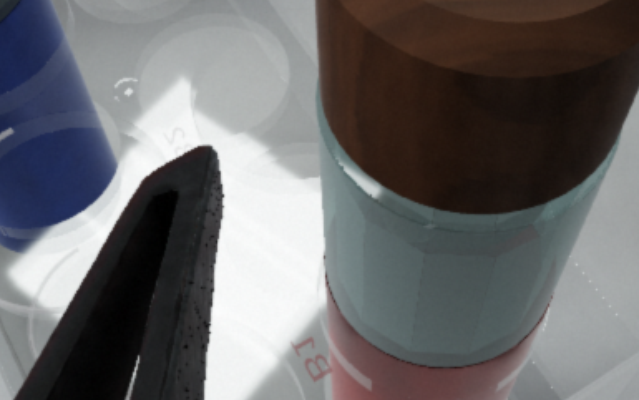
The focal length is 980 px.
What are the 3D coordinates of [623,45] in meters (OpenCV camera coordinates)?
(0.020, -0.010, 0.063)

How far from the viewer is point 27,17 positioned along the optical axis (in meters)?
0.141

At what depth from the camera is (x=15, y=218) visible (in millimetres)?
176

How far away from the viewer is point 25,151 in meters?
0.159

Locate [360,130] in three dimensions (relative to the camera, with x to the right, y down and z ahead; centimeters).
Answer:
(0.3, -0.5, 7.6)

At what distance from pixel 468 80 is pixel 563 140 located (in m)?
0.011

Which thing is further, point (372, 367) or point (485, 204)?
point (372, 367)

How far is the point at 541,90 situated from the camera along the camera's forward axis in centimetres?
6.4

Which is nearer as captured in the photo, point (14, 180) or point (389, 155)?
point (389, 155)

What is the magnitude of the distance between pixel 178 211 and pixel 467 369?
0.037m

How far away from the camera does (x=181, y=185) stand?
0.363 ft

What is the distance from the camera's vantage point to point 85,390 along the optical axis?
3.68 inches

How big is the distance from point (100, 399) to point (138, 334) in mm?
12

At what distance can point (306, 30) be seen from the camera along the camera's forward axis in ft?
0.788

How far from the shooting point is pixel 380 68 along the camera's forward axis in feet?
0.219
